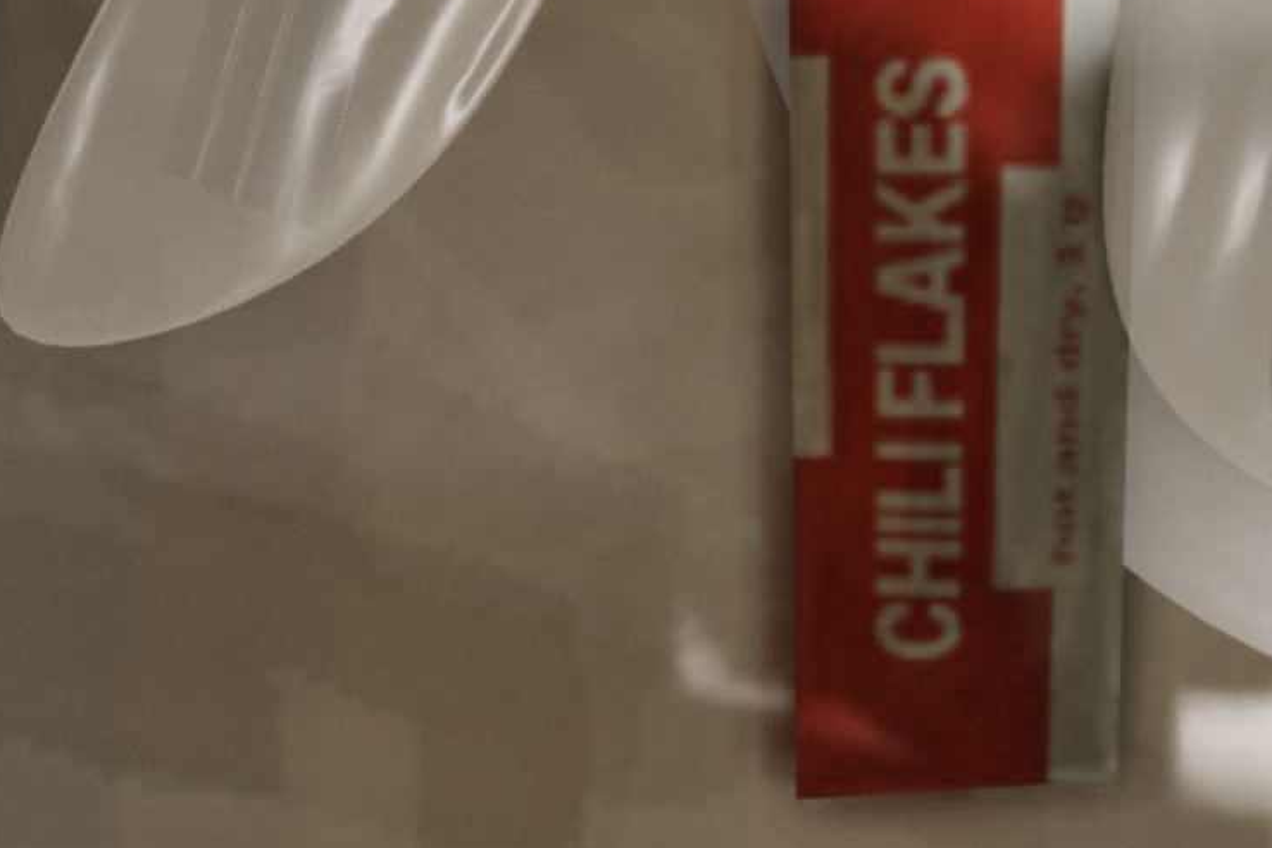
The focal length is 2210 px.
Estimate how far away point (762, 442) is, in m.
0.163
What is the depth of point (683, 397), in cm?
16.2
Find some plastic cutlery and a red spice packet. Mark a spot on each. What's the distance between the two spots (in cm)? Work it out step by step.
Plastic cutlery: at (295, 119), depth: about 14.9 cm
Red spice packet: at (891, 271), depth: about 15.7 cm
Difference in the image plane: about 4.1 cm
Depth difference = 15.7 - 14.9 = 0.8 cm
Straight-line distance = sqrt(difference in the image plane^2 + depth difference^2) = sqrt(4.1^2 + 0.8^2) = 4.2 cm
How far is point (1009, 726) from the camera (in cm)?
16.6
